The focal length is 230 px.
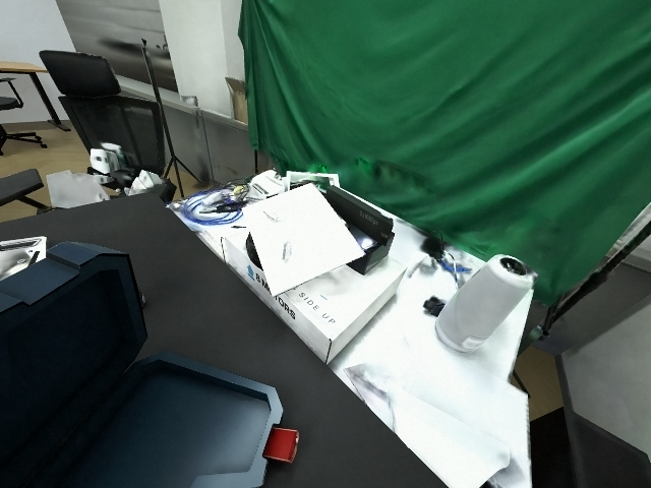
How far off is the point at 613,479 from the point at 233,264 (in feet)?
3.898

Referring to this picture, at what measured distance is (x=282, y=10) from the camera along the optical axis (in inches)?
47.74

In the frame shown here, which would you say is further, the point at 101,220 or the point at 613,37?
the point at 101,220

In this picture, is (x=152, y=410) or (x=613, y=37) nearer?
(x=152, y=410)

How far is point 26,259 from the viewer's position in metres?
0.581

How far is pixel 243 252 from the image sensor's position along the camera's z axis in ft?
1.997

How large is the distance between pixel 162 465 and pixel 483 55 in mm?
1280

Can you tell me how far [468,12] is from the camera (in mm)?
749

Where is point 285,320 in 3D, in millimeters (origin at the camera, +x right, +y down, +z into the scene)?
(-102, 194, 587)

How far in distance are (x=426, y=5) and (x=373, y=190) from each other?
2.316 ft

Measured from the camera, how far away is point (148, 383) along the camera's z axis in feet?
1.366

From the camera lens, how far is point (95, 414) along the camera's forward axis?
34.6 cm

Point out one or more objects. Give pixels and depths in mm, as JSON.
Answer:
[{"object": "white flat panel", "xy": [288, 226], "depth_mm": 577}]

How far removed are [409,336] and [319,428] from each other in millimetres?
314

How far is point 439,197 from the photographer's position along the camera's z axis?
3.350ft

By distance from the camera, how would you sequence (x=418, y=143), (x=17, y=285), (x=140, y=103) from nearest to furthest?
(x=17, y=285) < (x=418, y=143) < (x=140, y=103)

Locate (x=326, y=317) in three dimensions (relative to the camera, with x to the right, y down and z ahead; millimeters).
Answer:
(1, 154, 484)

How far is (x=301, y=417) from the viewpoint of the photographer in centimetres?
41.5
